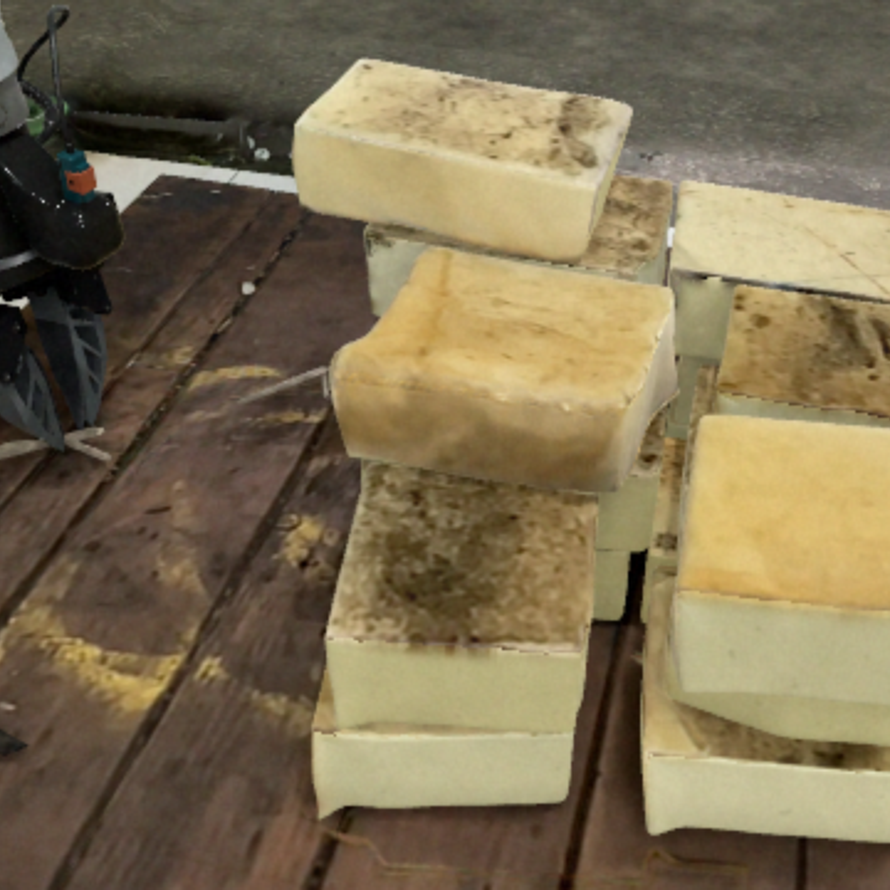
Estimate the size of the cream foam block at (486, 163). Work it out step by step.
Real size ≈ 15.0 cm
Endpoints: (294, 131), (610, 184)
Size in the image = sqrt((610 - 294)^2 + (184 - 131)^2) = 320 px
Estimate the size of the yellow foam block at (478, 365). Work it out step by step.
Real size ≈ 15.3 cm
Endpoints: (349, 343), (671, 400)
Size in the image = sqrt((671 - 349)^2 + (400 - 343)^2) = 327 px
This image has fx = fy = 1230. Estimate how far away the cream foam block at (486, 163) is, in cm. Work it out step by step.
Depth = focal length * real size / size in the image = 1230 * 15.0 / 320 = 57.7 cm
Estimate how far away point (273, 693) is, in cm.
55.9
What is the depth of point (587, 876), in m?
0.498
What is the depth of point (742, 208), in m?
0.644
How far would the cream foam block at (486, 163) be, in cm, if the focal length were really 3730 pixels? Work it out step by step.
Depth = focal length * real size / size in the image = 3730 * 15.0 / 320 = 174.8 cm
